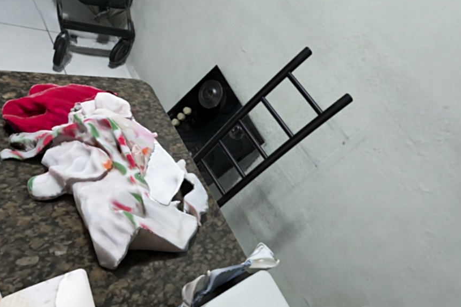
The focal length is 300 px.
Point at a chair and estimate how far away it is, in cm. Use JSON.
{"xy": [343, 104], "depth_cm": 73.2}
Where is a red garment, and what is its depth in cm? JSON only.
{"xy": [50, 101], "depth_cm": 57.1}
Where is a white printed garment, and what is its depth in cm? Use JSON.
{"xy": [113, 231], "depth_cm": 47.9}
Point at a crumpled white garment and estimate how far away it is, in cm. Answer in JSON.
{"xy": [167, 176], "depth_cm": 60.0}
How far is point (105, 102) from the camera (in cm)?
58.6
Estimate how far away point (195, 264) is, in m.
0.62
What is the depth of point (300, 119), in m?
1.19
